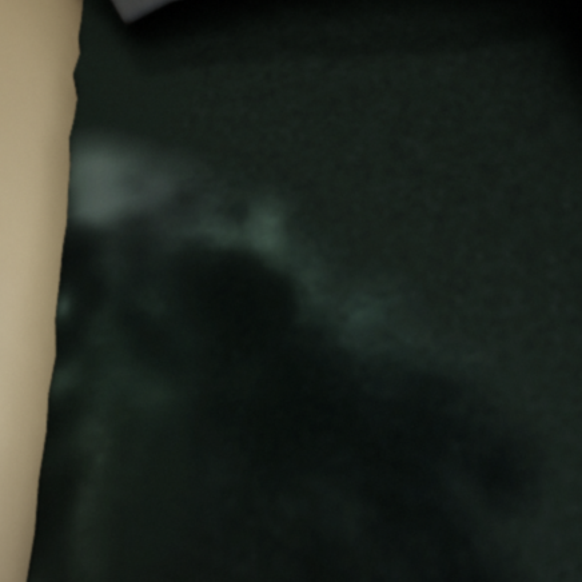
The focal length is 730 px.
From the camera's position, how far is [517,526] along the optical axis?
112 millimetres

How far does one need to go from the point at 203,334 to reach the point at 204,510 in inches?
1.20

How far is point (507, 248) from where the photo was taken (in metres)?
0.132

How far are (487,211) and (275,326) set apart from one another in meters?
0.046

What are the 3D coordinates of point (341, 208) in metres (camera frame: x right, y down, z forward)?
(0.010, -0.016, 0.139)

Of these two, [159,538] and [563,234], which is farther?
[563,234]

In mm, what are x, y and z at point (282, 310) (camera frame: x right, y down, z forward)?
(-1, 3, 130)

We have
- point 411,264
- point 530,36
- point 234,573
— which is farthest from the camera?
point 530,36

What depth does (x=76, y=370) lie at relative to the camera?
12.6 centimetres

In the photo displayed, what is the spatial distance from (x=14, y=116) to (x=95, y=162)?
33mm

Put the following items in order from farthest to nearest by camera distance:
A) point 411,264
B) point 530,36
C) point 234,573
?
point 530,36
point 411,264
point 234,573

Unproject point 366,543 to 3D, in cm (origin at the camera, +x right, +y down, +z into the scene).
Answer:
(1.1, 3.8, 11.0)

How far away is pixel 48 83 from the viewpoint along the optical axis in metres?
0.179

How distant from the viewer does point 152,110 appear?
15.9 cm

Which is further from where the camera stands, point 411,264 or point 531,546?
point 411,264

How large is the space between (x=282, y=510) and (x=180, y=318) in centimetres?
3.8

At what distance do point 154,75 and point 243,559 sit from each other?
0.108 m

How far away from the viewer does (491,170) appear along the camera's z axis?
13.9 centimetres

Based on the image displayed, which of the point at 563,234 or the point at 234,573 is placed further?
the point at 563,234

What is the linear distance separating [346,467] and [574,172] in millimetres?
71

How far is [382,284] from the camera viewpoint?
13.1 cm

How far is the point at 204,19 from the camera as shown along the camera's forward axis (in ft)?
0.562

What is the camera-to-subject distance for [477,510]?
11.3 centimetres
